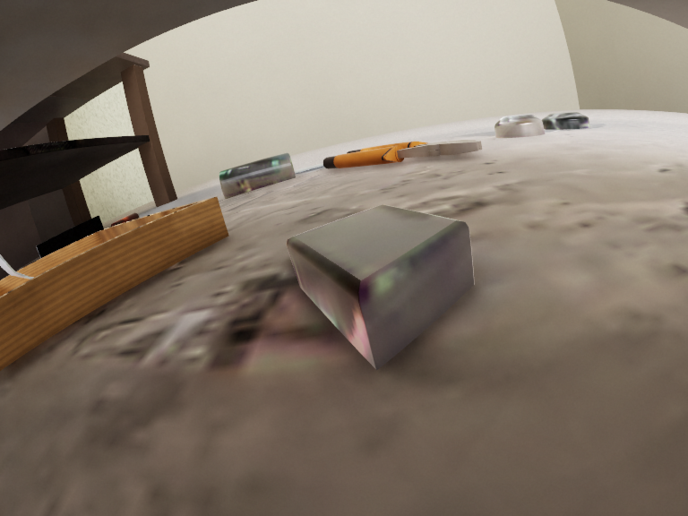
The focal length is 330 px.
Query: As seen in the photo, which lies farther from the camera: the point at 144,246 or the translucent cylinder at pixel 272,170?
Result: The translucent cylinder at pixel 272,170
Query: Determine the distance from the point at 437,228 to the translucent cylinder at pixel 272,170. Round it.
Result: 15 inches
Query: Is it the wooden tray at pixel 203,225 or the small grey block at pixel 399,253 that's farther from the camera?
Result: The wooden tray
Query: What is the depth value of the point at 180,251? Round it.
Result: 6 inches
